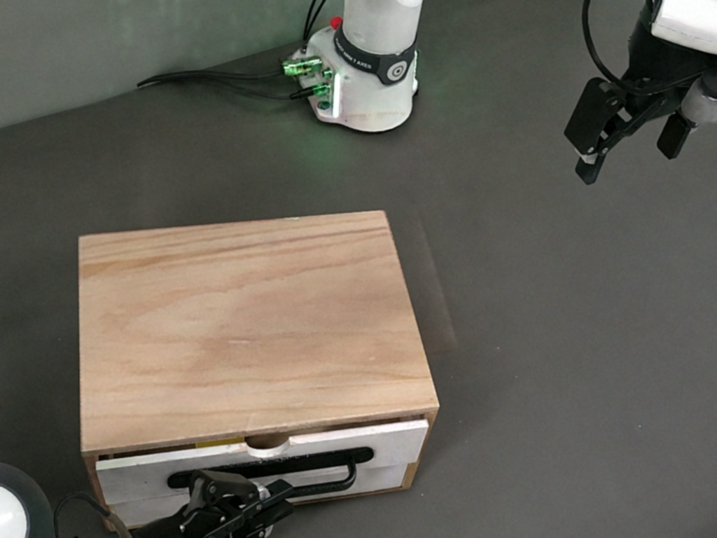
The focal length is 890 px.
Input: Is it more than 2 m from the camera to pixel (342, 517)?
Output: Nope
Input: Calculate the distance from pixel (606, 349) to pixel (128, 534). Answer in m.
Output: 0.710
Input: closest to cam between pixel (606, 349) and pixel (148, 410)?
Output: pixel (148, 410)
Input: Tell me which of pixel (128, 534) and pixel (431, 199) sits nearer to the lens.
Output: pixel (128, 534)
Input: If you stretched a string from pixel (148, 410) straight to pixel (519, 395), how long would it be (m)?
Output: 0.504
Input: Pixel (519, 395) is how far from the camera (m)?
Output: 1.149
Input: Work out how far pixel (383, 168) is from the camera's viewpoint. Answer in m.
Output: 1.369
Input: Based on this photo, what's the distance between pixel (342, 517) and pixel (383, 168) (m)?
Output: 0.562
